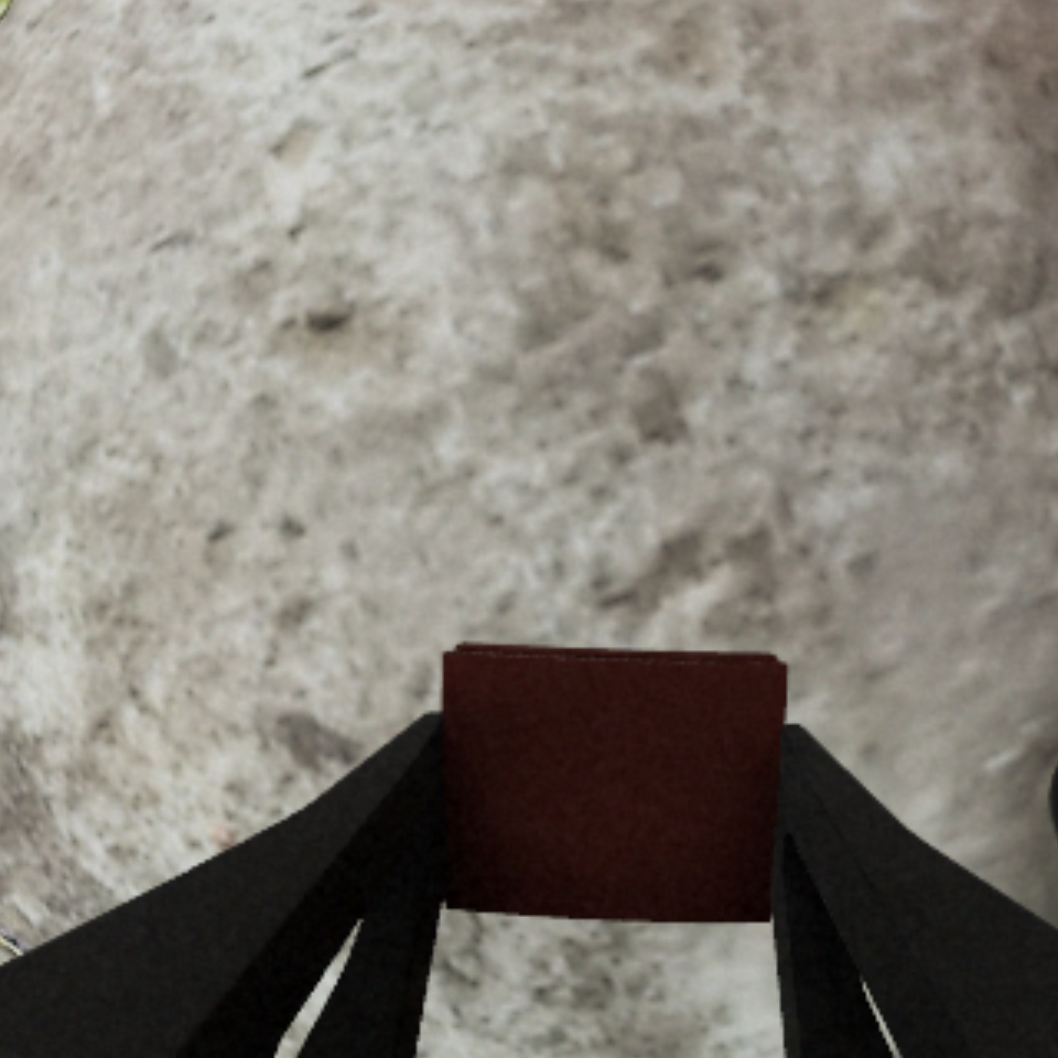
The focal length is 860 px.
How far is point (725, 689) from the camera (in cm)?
10.6
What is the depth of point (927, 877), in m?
0.067
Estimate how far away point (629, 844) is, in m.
0.106
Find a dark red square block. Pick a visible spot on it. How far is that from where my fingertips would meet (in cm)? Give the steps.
Where the fingertips would meet: pixel (612, 755), depth ≈ 11.2 cm
Dark red square block: pixel (553, 729), depth ≈ 10.6 cm
Forward = object depth - fingertip depth = 10.6 - 11.2 = -0.6 cm
Right of the fingertips ≈ -0.7 cm
Down from the fingertips ≈ -0.5 cm
Distance = √(forward² + right² + down²) = √((-0.6)² + (-0.7)² + (-0.5)²) = 1.0 cm
